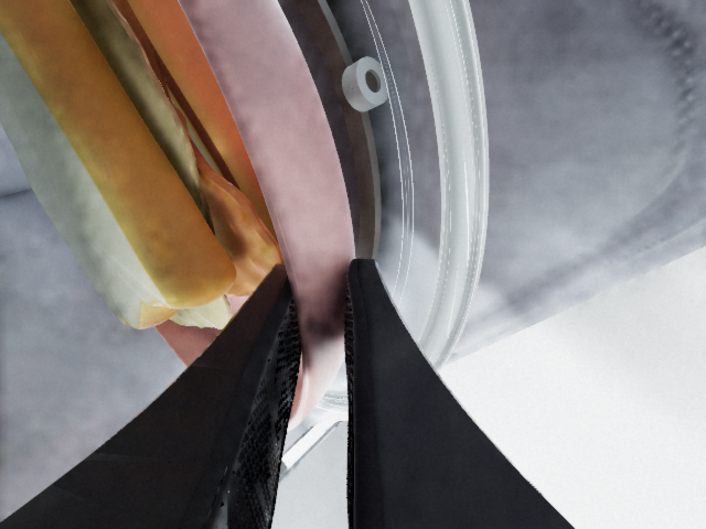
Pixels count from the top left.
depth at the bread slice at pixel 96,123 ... 8.5 cm
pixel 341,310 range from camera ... 8.4 cm
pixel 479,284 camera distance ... 9.7 cm
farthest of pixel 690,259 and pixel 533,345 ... pixel 533,345
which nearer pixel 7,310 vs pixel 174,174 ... pixel 174,174
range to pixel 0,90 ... 10.7 cm
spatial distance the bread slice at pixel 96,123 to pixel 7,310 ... 21.2 cm
